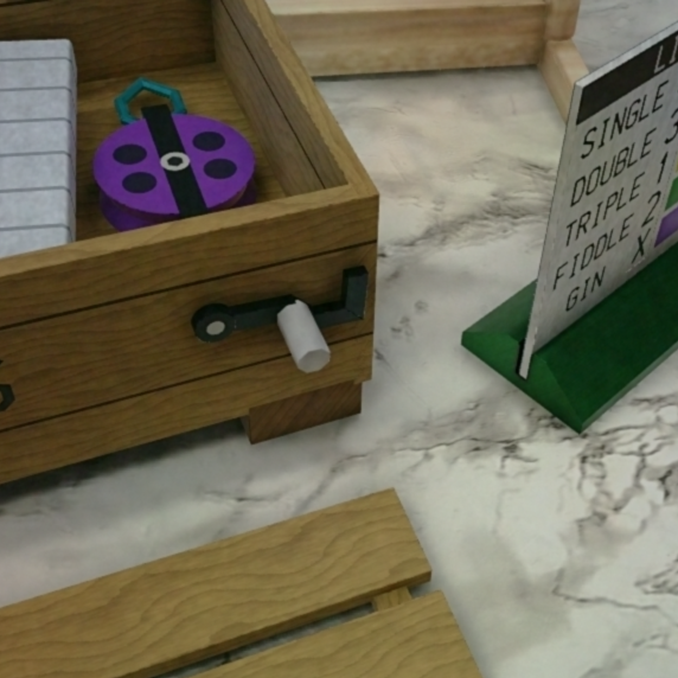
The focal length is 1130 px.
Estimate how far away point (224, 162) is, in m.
0.449
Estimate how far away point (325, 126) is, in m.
0.397
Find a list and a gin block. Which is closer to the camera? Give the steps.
List: pixel (619, 109), depth ≈ 39.3 cm
Gin block: pixel (153, 161), depth ≈ 44.4 cm
Depths: 39.3 < 44.4
Closer to the camera: list
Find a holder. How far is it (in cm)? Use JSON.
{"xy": [589, 378], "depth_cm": 46.6}
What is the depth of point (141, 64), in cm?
50.7
